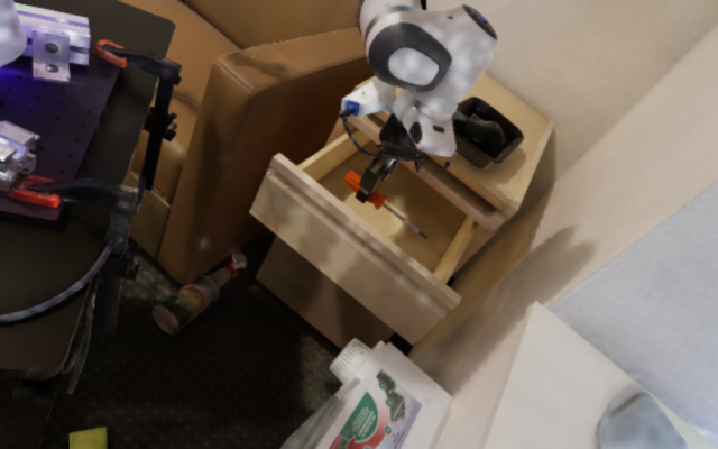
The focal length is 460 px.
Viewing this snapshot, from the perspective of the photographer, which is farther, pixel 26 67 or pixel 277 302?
pixel 277 302

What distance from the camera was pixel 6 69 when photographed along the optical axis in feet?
1.685

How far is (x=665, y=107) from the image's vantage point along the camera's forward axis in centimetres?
87.4

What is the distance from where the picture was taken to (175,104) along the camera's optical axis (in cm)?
105.5

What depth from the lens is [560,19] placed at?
1154 mm

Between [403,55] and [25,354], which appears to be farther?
[403,55]

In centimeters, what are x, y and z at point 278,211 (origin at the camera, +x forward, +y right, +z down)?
(81.5, -14.2, -2.3)

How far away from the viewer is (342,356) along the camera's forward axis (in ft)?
2.187

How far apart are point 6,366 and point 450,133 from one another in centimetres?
59.2

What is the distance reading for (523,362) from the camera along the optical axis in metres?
0.549

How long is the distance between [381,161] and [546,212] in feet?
1.832

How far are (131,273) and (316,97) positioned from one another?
652mm

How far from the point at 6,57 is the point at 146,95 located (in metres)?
0.178

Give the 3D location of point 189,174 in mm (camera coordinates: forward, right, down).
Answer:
(981, -363, -107)

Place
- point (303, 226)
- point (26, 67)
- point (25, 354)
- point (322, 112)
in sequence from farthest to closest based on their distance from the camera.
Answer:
point (322, 112) > point (303, 226) > point (26, 67) > point (25, 354)

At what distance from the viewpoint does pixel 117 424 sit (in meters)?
1.003

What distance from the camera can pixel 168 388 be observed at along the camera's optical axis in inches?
43.17
